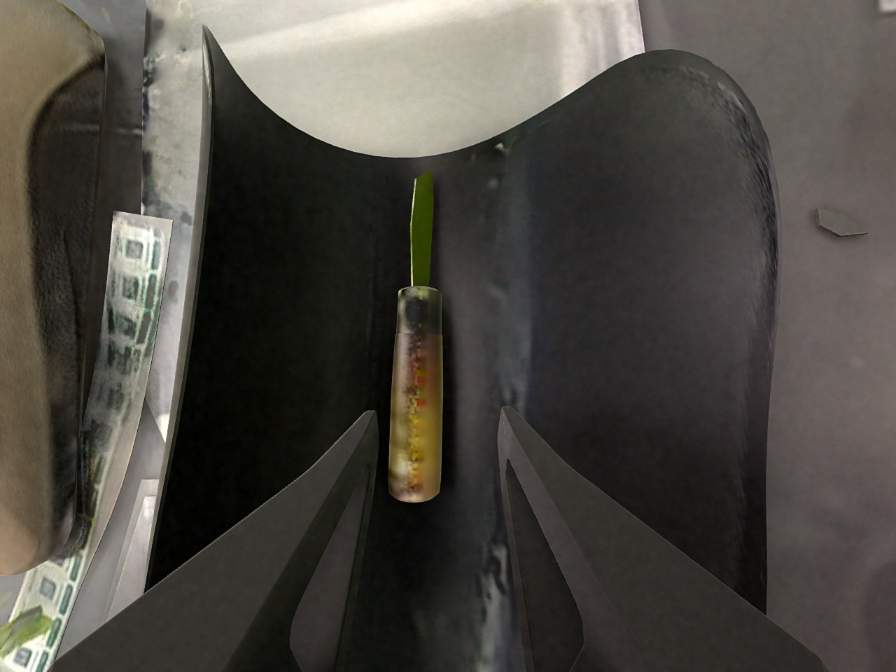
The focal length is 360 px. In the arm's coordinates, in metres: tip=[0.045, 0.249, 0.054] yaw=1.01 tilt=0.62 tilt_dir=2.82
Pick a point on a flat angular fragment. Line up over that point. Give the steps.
Flat angular fragment: at (843, 227)
Where the gripper would land: (464, 395)
Error right in the picture: about 0.184 m
Error up in the picture: about 0.087 m
Picture right, in the arm's axes = (cos(yaw), sin(yaw)) = (cos(1.01), sin(1.01)) = (0.532, 0.847)
Picture up, in the arm's axes = (-sin(yaw), cos(yaw)) = (-0.847, 0.532)
Move = error right * picture right + error up * picture up = 0.184 * (0.532, 0.847) + 0.087 * (-0.847, 0.532) = (0.024, 0.202) m
New position = tip + move = (0.045, 0.249) + (0.024, 0.202) = (0.069, 0.451) m
Distance to move = sqrt(0.024^2 + 0.202^2) = 0.203 m
Lined up before moving (within 0.02 m)? 0.203 >= 0.02, so no
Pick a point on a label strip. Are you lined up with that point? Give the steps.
Label strip: at (134, 318)
Where the gripper would land: (464, 395)
Error right in the picture: about -0.204 m
Error up in the picture: about 0.039 m
Picture right, in the arm's axes = (cos(yaw), sin(yaw)) = (cos(1.01), sin(1.01)) = (0.532, 0.847)
Picture up, in the arm's axes = (-sin(yaw), cos(yaw)) = (-0.847, 0.532)
Move = error right * picture right + error up * picture up = -0.204 * (0.532, 0.847) + 0.039 * (-0.847, 0.532) = (-0.142, -0.152) m
New position = tip + move = (0.045, 0.249) + (-0.142, -0.152) = (-0.097, 0.097) m
Distance to move = sqrt((-0.142)^2 + (-0.152)^2) = 0.208 m
Lined up (within 0.02 m)? 0.208 >= 0.02, so no
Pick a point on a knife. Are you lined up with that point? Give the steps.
Knife: at (418, 322)
Where the gripper would land: (464, 395)
Error right in the picture: about -0.021 m
Error up in the picture: about 0.036 m
Picture right, in the arm's axes = (cos(yaw), sin(yaw)) = (cos(1.01), sin(1.01)) = (0.532, 0.847)
Picture up, in the arm's axes = (-sin(yaw), cos(yaw)) = (-0.847, 0.532)
Move = error right * picture right + error up * picture up = -0.021 * (0.532, 0.847) + 0.036 * (-0.847, 0.532) = (-0.042, 0.001) m
New position = tip + move = (0.045, 0.249) + (-0.042, 0.001) = (0.003, 0.250) m
Distance to move = sqrt((-0.042)^2 + 0.001^2) = 0.042 m
Lined up (within 0.02 m)? 0.042 >= 0.02, so no
